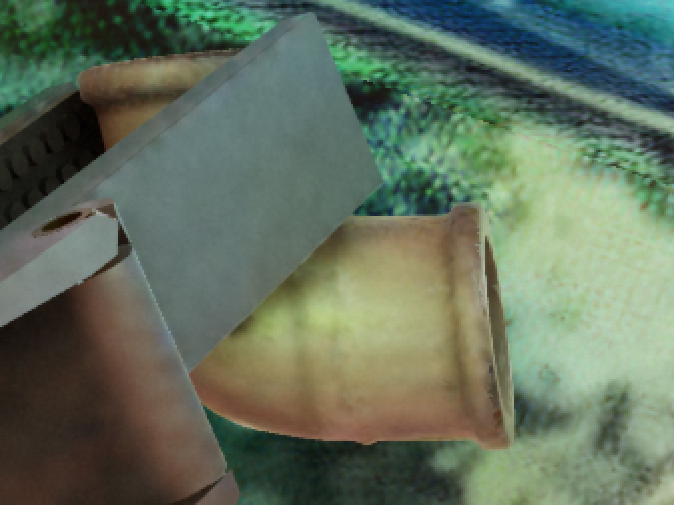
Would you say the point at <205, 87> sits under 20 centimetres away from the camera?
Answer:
No
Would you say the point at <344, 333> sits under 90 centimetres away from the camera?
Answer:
Yes
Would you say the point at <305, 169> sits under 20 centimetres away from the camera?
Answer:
No
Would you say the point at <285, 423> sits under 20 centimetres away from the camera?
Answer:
No
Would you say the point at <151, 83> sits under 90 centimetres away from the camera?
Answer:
Yes
